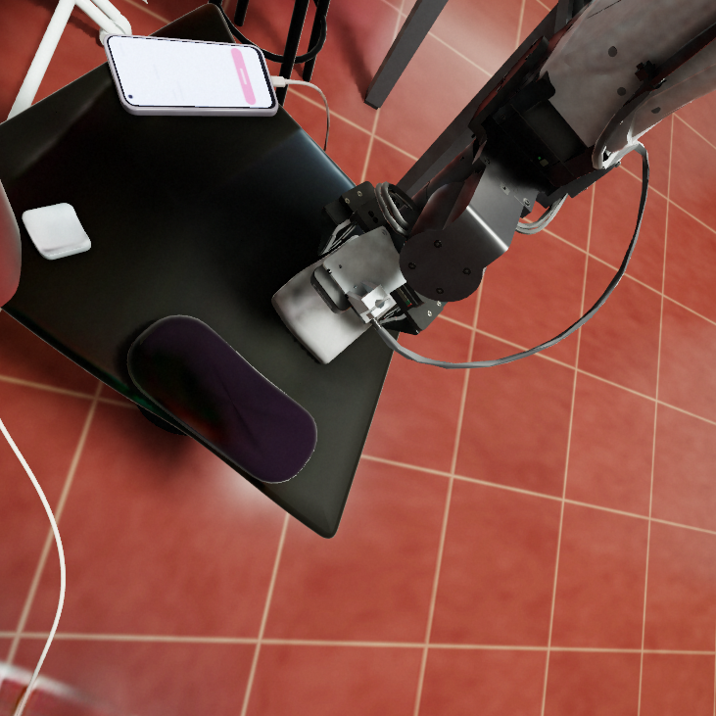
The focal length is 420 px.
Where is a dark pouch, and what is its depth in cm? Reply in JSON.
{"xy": [167, 366], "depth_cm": 37.4}
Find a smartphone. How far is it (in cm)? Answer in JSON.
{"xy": [188, 69], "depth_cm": 44.3}
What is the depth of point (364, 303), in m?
0.324
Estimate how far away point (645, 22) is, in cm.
17.1
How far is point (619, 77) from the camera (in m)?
0.194
